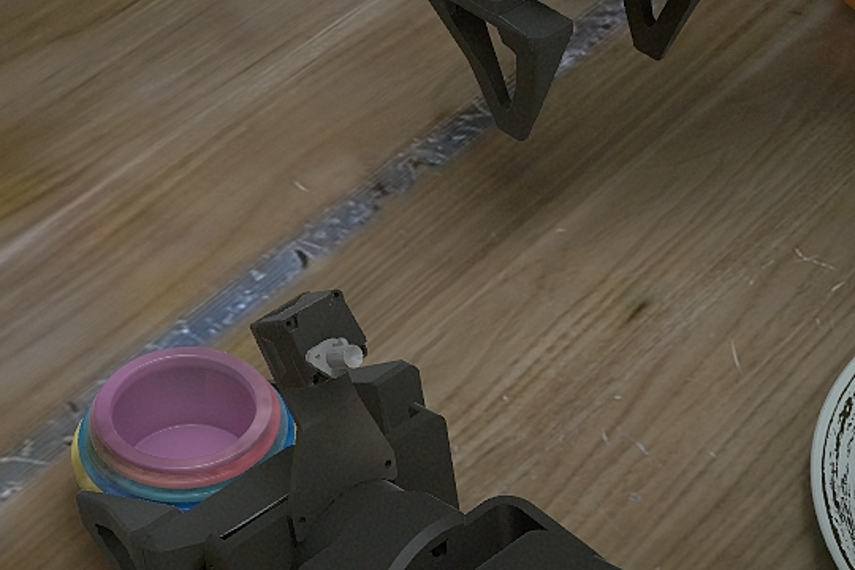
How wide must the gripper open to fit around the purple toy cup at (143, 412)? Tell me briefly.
The purple toy cup at (143, 412) is approximately 6.5 centimetres in width.
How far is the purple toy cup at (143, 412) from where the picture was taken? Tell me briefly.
The z-distance from the camera to the purple toy cup at (143, 412) is 93.2 centimetres.
